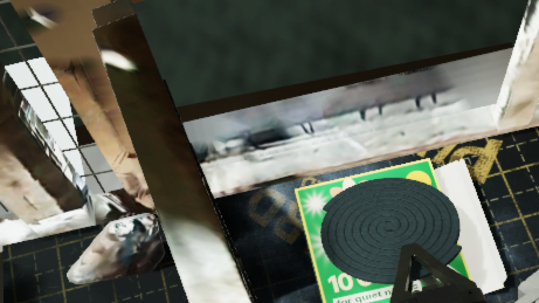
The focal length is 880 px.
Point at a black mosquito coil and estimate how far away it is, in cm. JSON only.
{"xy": [413, 217], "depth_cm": 79.1}
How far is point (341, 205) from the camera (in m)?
0.825
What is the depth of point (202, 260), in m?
0.479
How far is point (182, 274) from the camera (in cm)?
47.7
